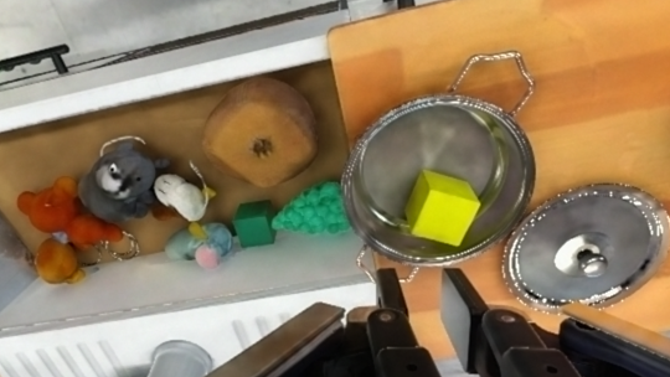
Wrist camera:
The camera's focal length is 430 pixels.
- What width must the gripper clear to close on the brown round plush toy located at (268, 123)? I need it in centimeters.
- 7.4 centimeters
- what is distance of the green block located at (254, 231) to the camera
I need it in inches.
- 14.4 inches
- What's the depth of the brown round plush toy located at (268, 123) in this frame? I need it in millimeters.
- 277 millimeters
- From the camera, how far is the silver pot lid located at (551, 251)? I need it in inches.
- 10.7 inches
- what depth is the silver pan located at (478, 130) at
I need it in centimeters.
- 23.9 centimeters
